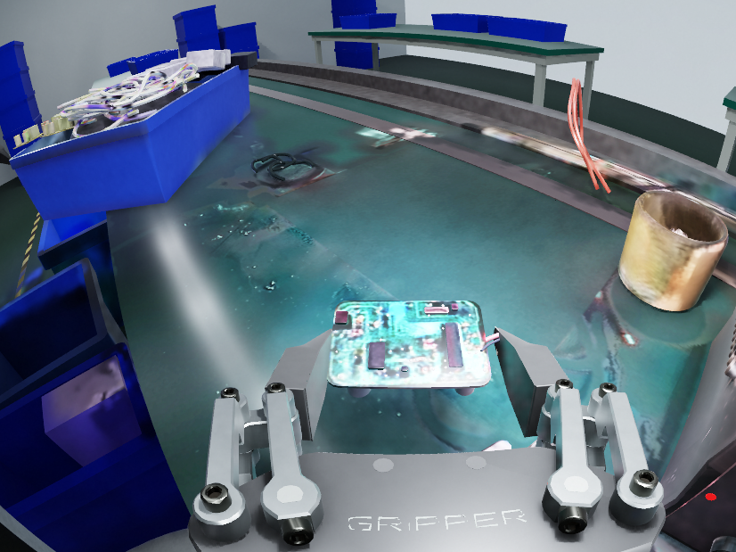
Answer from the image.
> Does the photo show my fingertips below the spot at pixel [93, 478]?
no
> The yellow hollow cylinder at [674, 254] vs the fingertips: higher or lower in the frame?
higher
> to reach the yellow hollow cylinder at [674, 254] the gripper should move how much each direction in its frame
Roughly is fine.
right 7 in, then up 1 in, then forward 2 in
